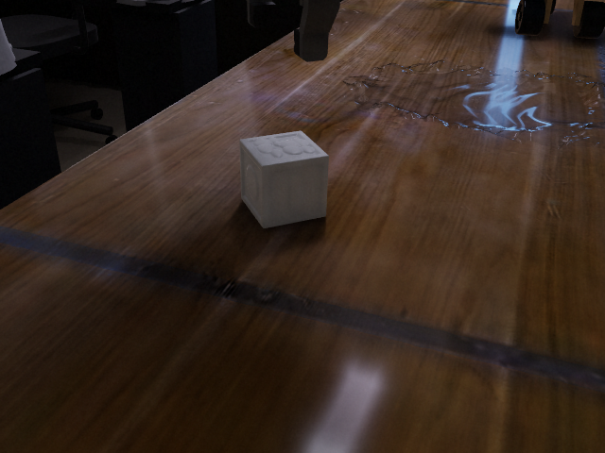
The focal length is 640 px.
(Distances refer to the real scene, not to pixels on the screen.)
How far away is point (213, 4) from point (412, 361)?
1.039 meters

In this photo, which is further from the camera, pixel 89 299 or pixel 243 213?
pixel 243 213

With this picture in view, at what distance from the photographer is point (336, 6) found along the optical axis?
38.5 centimetres

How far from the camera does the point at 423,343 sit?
0.380 m

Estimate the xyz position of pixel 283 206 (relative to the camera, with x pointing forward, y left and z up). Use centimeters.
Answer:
(48.8, 1.5, 1.6)

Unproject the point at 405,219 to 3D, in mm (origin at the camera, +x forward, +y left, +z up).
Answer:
(508, -82, 6)

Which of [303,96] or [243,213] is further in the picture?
[303,96]

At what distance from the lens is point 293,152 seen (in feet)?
1.589

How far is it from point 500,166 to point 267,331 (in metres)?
0.319

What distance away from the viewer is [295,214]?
1.627ft

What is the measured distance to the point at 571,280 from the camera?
17.31 inches

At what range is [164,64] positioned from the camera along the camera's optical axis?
1.186 metres

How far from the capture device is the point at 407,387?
1.144 feet

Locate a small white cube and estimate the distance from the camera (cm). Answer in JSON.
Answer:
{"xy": [296, 167], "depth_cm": 47.5}

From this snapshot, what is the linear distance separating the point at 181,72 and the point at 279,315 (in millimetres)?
878

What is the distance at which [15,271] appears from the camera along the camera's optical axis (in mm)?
435

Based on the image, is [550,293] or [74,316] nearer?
[74,316]

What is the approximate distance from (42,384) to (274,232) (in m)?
0.202
